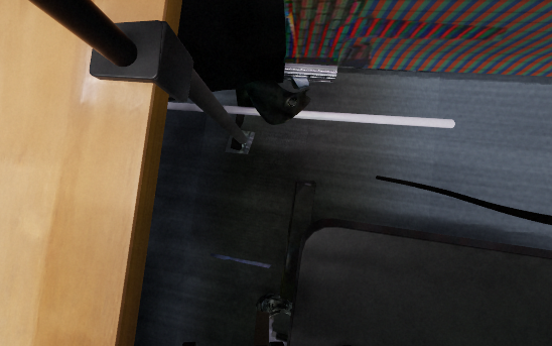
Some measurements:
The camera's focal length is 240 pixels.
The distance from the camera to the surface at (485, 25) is 66.3 cm.
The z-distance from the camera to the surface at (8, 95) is 15.7 cm.
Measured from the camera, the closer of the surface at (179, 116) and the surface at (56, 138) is the surface at (56, 138).
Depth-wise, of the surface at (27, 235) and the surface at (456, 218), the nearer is the surface at (27, 235).
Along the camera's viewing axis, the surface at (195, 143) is 101.5 cm out.
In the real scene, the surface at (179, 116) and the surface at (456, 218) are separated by 116.2 cm, point to point.
